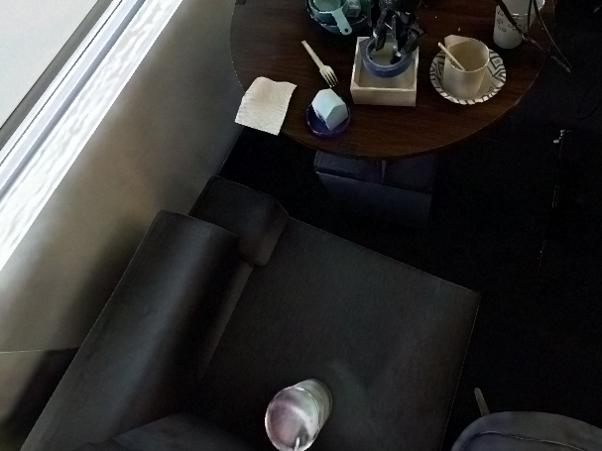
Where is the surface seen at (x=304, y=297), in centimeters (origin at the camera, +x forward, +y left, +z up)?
(149.6, -2.8, -21.9)

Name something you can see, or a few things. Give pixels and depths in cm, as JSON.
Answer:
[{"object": "cream mug", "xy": [456, 80], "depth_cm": 71.6}, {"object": "napkin", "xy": [254, 109], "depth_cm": 88.7}]

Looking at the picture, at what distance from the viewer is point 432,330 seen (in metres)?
1.37

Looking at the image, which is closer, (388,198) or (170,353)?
(170,353)

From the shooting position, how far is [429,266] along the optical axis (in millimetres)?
1707

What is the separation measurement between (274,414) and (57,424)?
0.52 m

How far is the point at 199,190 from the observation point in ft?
6.04

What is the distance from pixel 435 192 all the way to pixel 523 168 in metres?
0.40

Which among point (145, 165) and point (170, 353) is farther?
point (145, 165)

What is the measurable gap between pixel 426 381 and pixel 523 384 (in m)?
0.47

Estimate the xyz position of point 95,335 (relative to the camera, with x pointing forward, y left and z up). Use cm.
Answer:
(120.3, 51.8, -25.3)

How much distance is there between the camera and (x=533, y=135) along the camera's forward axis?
170.1 cm

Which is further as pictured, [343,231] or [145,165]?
[343,231]

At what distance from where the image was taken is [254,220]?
4.545 feet

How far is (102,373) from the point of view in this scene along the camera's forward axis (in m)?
1.18

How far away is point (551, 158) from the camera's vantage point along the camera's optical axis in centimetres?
166.4

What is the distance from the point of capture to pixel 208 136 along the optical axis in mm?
1730

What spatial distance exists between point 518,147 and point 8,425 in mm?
2062
